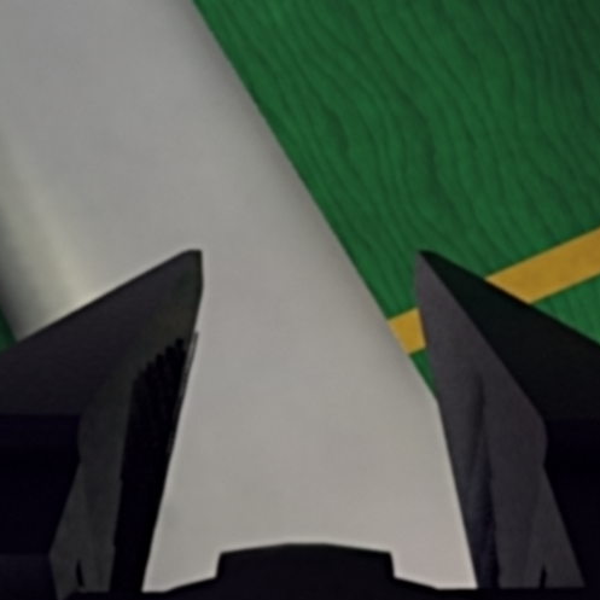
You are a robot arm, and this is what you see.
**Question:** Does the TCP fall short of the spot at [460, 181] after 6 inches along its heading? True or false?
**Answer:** false

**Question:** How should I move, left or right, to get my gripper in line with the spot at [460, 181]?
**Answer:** right

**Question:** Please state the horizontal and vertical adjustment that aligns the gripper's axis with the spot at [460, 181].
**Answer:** 1.7 inches to the right and 0.5 inches down

